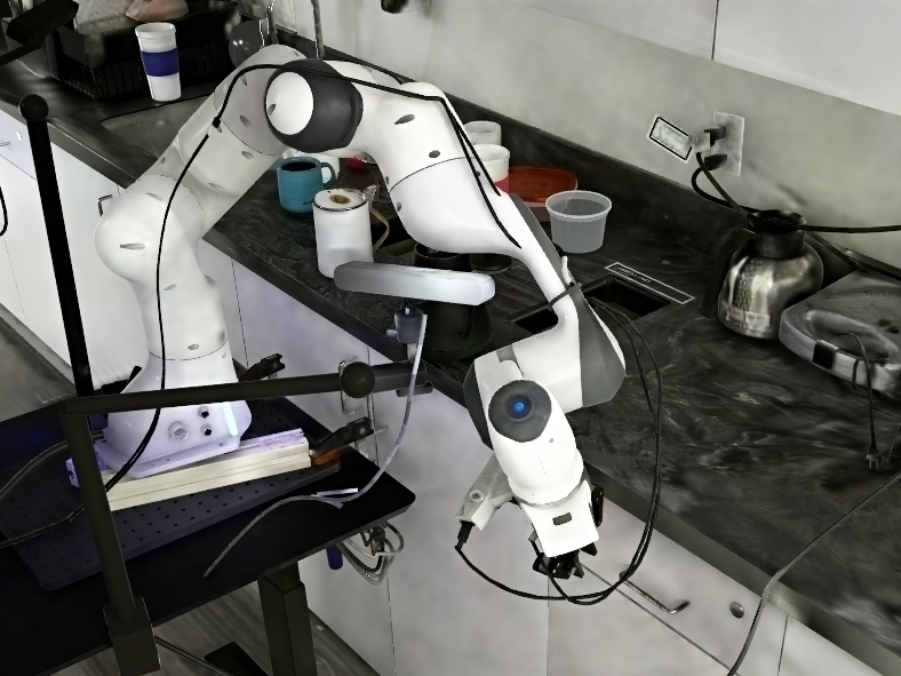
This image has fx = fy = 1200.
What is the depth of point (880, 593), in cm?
137.7
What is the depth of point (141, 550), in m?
1.621
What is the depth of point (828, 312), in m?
1.755
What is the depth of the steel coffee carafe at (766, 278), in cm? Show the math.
Real size ≈ 17.3 cm
Edges: (744, 338), (783, 233)
Apparent size = √((783 − 744)² + (338 − 233)²) = 112 px
Depth = focal length × real size ÷ apparent size = 1200 × 17.3 ÷ 112 = 185.4 cm
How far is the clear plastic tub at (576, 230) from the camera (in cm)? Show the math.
Real size ≈ 9.9 cm
Edges: (549, 221), (606, 221)
Apparent size = 606 − 549 = 57 px
Depth = focal length × real size ÷ apparent size = 1200 × 9.9 ÷ 57 = 208.4 cm
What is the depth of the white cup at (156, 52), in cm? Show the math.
Real size ≈ 17.6 cm
Edges: (154, 23), (161, 100)
Apparent size = √((161 − 154)² + (100 − 23)²) = 77 px
Depth = focal length × real size ÷ apparent size = 1200 × 17.6 ÷ 77 = 274.3 cm
